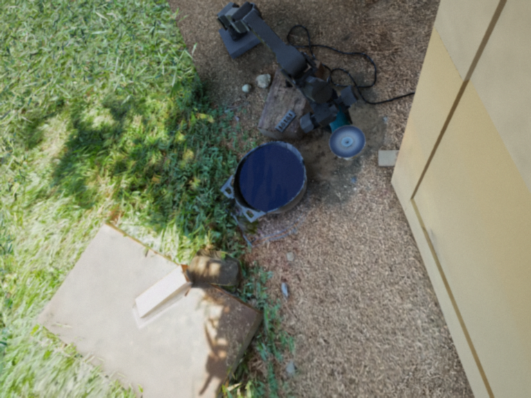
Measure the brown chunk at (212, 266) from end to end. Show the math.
Real span ≈ 16.3 cm
Endpoints: (189, 264), (241, 270)
Span in the image = √((241 − 189)² + (270 − 264)²) = 52 px
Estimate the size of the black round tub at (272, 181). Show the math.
Real span ≈ 25.3 cm
Endpoints: (241, 207), (299, 152)
Span in the image = √((299 − 241)² + (207 − 152)²) = 80 px
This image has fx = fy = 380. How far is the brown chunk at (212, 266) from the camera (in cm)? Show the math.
Distance from the camera = focal length × real span ÷ span in the image = 380 × 16.3 ÷ 52 = 119.1 cm
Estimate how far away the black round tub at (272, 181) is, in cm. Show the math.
Distance from the camera = focal length × real span ÷ span in the image = 380 × 25.3 ÷ 80 = 120.2 cm
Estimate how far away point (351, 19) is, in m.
1.365
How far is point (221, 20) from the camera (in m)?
1.355
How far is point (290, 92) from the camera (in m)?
1.294
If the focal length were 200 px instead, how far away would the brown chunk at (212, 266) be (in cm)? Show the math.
Distance from the camera = focal length × real span ÷ span in the image = 200 × 16.3 ÷ 52 = 62.7 cm
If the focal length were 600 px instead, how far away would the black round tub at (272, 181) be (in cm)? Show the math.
Distance from the camera = focal length × real span ÷ span in the image = 600 × 25.3 ÷ 80 = 189.8 cm
